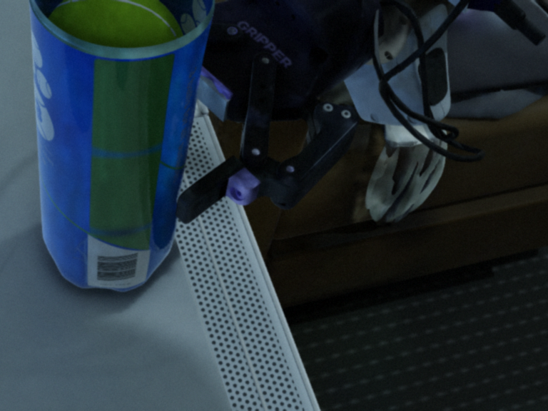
point x=284, y=408 distance from lens - 67.9 cm
point x=231, y=212 camera range - 76.7 cm
point x=75, y=245 camera range - 46.6 cm
distance between point x=75, y=245 and point x=284, y=408 - 27.3 cm
point x=504, y=152 z distance from camera - 116.6 cm
point x=447, y=317 camera depth - 146.5 cm
